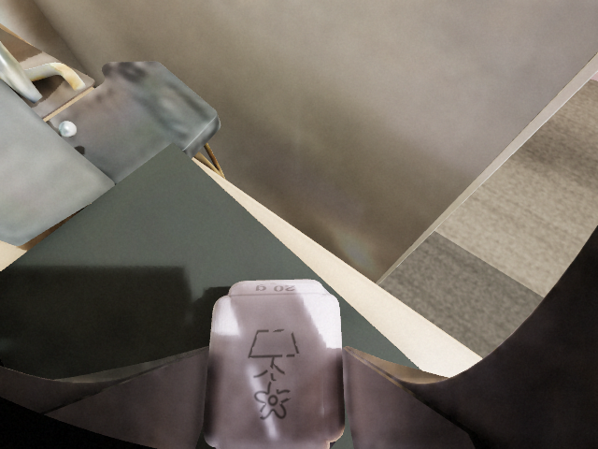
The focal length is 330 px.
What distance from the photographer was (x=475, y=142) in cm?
21.8

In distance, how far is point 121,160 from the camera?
0.21 metres

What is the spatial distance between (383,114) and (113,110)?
7.67 inches

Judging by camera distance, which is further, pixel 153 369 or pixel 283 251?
pixel 283 251

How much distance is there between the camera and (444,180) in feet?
0.86

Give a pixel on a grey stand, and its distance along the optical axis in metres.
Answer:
[52,154], 0.184 metres

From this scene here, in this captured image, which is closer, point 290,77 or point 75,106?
point 75,106

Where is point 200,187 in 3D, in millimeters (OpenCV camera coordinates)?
(-62, -23, 205)

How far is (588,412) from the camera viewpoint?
0.02 metres

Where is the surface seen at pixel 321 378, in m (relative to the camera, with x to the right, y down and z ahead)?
(0.007, 0.050, 0.106)

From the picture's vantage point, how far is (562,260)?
3.245 ft

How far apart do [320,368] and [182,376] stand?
43 mm

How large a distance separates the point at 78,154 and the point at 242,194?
9.7 centimetres

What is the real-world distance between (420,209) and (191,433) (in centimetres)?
27.2

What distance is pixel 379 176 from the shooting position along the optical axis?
313mm

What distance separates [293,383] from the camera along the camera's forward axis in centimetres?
10.5

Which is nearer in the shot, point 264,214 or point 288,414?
point 288,414

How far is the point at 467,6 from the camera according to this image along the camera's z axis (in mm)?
161
